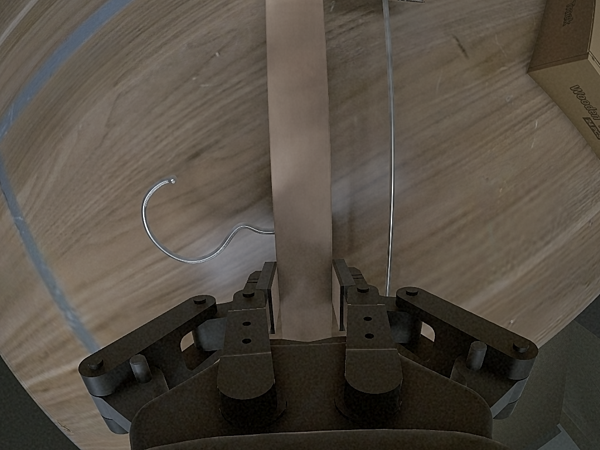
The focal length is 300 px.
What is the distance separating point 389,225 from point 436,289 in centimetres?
9.7

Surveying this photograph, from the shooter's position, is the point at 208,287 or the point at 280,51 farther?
the point at 208,287

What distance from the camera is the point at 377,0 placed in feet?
0.526

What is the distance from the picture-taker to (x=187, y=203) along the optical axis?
0.630ft

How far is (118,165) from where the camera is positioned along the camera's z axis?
186 mm

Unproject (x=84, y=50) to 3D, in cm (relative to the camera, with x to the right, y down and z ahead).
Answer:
(-17.0, -13.8, 16.4)

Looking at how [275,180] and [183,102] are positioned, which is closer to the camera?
[275,180]

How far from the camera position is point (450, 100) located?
0.577ft

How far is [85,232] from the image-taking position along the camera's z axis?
0.197 meters

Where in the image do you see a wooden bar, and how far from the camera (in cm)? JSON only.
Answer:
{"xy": [299, 266], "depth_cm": 14.6}

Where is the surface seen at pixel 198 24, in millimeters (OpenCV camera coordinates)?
(-69, -137, 164)

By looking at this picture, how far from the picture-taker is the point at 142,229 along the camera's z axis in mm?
196

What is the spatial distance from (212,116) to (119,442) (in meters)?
0.397

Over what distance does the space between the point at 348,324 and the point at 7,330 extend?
415 mm

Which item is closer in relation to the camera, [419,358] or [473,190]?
[419,358]

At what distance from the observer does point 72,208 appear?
0.192 m

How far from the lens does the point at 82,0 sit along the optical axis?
152mm

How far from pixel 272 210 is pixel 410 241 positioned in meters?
0.097
